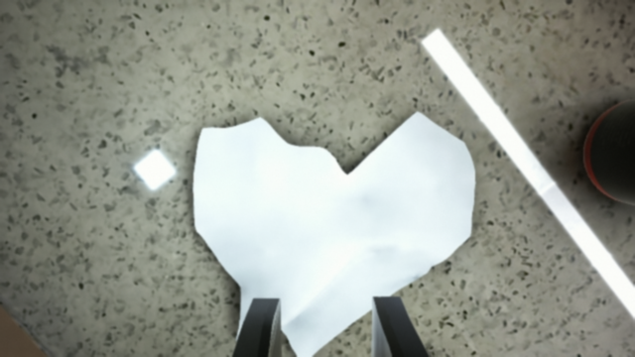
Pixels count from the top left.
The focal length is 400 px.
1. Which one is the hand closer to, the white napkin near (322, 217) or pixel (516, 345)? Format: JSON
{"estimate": "white napkin near (322, 217)"}
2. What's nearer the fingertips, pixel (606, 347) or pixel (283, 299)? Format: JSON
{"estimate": "pixel (283, 299)"}
